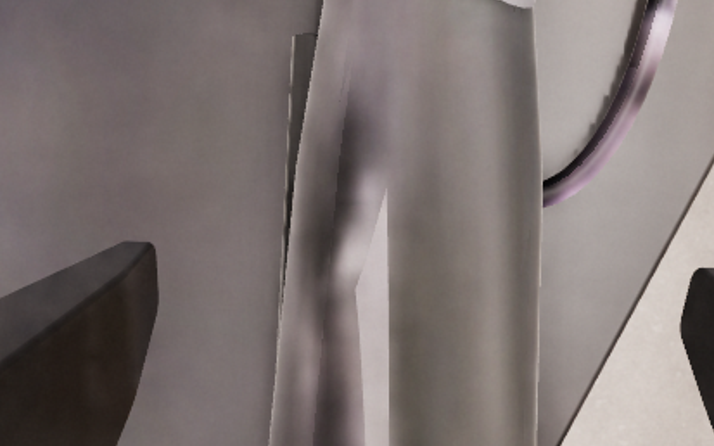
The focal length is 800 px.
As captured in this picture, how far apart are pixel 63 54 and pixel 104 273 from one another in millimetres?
102

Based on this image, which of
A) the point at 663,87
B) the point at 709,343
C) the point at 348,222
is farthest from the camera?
the point at 663,87

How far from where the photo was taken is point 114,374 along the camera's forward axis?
0.093m

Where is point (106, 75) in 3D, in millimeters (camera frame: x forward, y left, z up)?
(176, 56, 33)

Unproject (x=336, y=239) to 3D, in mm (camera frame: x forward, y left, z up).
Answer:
(133, 3, -3)

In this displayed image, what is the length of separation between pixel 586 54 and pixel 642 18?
0.046ft

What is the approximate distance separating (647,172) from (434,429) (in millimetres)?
78

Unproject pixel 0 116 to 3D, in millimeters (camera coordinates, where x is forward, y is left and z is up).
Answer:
(177, 80, 24)

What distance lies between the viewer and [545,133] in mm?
174

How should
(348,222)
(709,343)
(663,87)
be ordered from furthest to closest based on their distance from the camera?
(663,87), (348,222), (709,343)

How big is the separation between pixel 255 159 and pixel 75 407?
3.88 inches

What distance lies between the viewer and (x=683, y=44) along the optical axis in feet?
0.569

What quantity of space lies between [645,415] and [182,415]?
89.2 centimetres

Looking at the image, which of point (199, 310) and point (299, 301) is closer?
point (299, 301)

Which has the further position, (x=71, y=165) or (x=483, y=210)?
(x=71, y=165)

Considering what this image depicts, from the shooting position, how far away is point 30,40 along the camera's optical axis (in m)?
0.176

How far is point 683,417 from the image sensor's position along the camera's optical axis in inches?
37.88

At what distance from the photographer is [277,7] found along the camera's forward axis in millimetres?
175

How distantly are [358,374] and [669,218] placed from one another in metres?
0.084

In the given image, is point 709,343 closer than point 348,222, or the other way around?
point 709,343

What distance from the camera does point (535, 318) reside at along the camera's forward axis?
0.145m

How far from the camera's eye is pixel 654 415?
0.963 meters

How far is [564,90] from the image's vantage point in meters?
0.174
